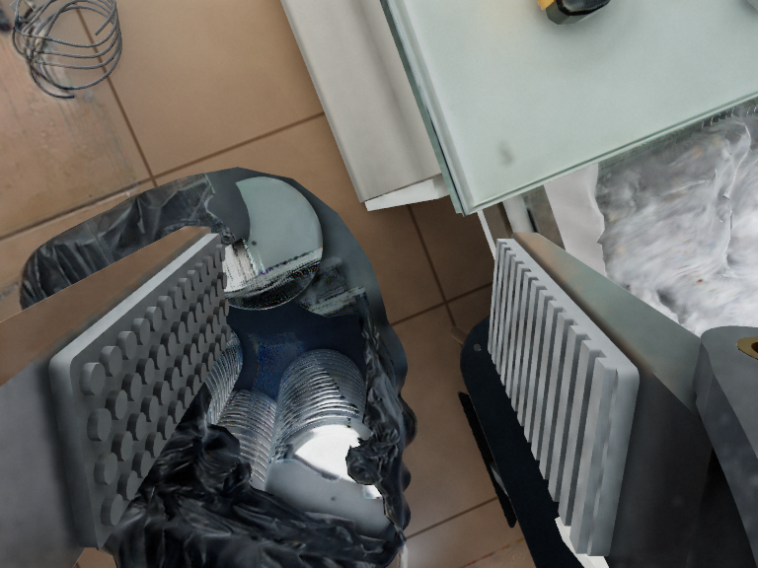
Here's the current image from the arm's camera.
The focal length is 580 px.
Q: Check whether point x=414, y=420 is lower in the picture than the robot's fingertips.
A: Yes.
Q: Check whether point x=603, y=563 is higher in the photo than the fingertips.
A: No.
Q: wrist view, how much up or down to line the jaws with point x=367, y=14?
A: 9.4 cm up relative to the gripper axis.
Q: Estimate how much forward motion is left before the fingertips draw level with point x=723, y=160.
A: 20.4 cm in the pointing direction.
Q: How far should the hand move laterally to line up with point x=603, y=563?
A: My estimate is 16.9 cm to the right.
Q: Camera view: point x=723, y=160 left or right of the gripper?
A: Going by the photo, right.
